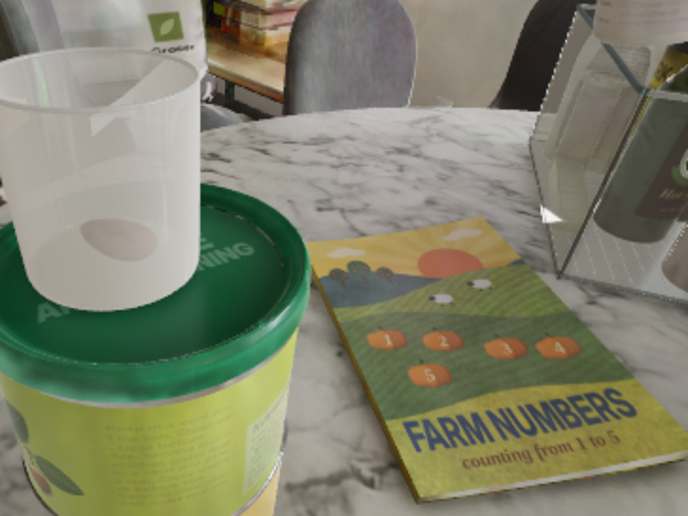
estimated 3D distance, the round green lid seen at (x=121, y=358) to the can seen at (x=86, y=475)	36 mm
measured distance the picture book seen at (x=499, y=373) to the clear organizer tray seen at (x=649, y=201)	143 mm
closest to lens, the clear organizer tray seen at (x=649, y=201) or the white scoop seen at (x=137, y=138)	the white scoop
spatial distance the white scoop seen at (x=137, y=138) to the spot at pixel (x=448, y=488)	201 mm
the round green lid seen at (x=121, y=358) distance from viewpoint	107 mm
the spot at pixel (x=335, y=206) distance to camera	437 mm
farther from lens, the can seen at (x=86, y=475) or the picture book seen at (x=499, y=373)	the picture book
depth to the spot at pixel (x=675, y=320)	380 mm
